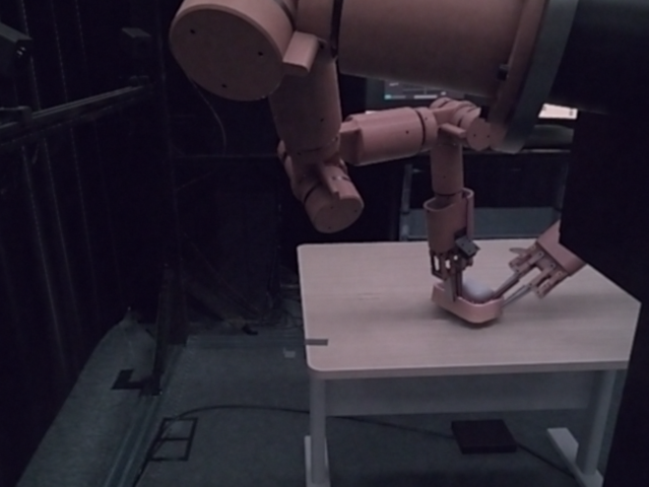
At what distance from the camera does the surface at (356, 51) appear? 40 cm.
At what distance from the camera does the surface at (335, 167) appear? 69 cm.
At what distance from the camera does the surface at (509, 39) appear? 37 cm.
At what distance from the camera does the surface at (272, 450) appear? 162 cm.
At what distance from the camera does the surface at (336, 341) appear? 97 cm.
